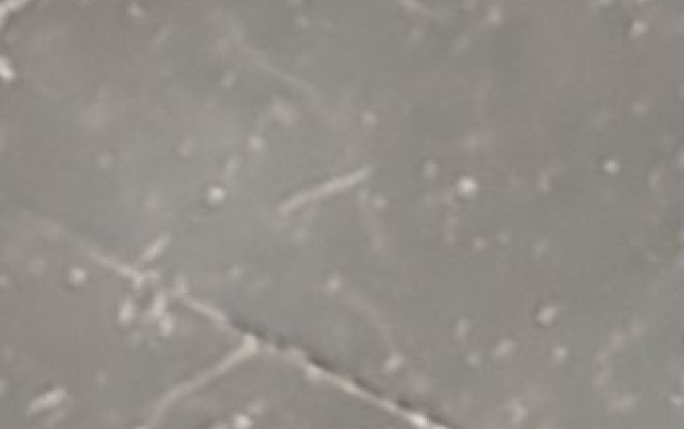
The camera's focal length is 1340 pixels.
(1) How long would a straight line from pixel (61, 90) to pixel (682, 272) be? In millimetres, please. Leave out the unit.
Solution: 109
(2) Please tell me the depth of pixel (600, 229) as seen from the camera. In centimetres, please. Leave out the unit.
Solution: 22.9
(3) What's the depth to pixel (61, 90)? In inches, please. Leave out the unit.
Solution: 8.6
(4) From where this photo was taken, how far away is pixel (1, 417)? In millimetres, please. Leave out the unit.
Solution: 226
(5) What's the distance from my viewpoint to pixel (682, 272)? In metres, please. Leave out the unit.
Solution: 0.231
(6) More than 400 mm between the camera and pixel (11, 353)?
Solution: no
